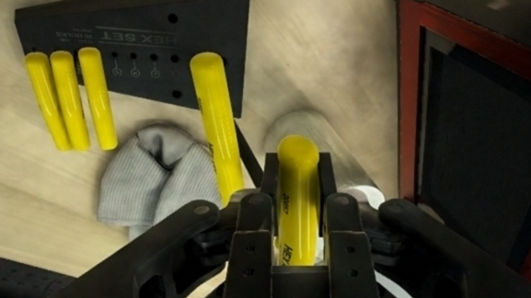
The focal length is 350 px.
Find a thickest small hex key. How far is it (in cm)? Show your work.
Location: (103, 118)
Endpoints: (87, 47), (109, 149)
Size in pixels = sqrt((109 - 87)^2 + (149 - 47)^2) = 104 px
Real size ≈ 7.8 cm
Depth = focal length * real size / size in pixels = 350 * 7.8 / 104 = 26.2 cm
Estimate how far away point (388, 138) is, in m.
0.571
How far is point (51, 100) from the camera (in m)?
0.243
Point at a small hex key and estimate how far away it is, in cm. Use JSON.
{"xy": [71, 113], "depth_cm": 24.7}
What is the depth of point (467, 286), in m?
0.094
